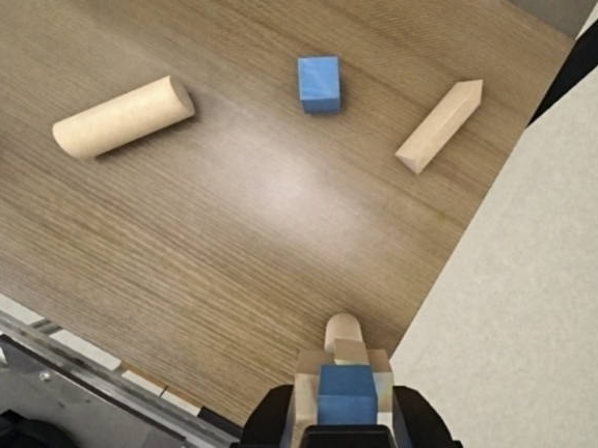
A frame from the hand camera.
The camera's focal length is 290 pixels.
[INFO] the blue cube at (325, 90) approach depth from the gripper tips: 64 mm
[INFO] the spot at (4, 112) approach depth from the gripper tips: 94 mm
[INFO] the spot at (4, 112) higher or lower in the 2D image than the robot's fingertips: higher
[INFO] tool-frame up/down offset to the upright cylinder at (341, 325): up by 17 mm
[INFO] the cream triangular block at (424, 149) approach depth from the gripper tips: 74 mm
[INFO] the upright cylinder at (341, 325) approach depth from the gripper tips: 69 mm
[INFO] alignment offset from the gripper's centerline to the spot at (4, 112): left by 281 mm; up by 188 mm
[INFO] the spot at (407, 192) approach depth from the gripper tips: 96 mm
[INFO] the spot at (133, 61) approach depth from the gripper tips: 94 mm
